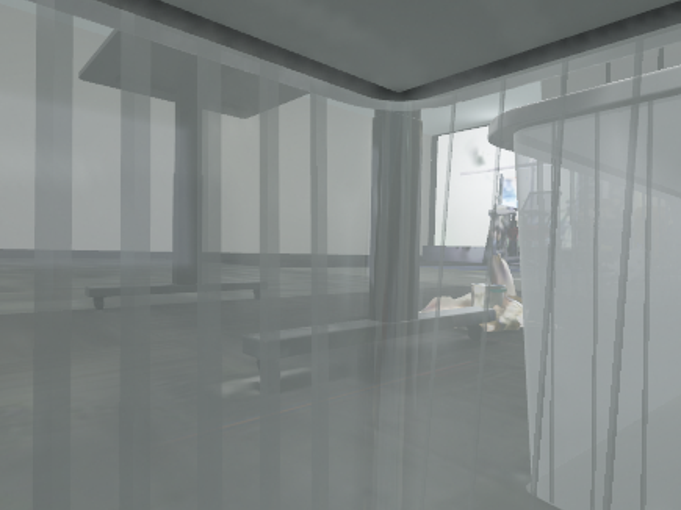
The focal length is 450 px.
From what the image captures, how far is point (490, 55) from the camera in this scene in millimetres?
231

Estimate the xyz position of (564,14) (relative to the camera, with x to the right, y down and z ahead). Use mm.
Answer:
(96, -107, 189)

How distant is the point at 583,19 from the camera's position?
19.2cm

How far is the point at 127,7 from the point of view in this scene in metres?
0.192

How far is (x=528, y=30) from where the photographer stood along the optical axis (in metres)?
0.204

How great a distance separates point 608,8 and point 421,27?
77 millimetres

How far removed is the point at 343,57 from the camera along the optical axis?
0.241 metres

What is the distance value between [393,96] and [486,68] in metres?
0.062

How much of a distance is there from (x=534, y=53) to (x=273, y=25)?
5.24 inches

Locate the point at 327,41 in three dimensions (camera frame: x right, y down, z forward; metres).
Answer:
(-0.006, -0.112, 0.224)

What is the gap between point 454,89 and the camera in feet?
0.873

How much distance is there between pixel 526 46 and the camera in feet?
0.719

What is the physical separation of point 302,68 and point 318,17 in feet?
0.164

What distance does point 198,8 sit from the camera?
19.8cm

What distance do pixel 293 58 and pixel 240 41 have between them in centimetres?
3.2

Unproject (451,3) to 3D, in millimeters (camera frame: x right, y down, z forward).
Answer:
(47, -109, 186)

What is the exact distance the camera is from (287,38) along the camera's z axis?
0.222m
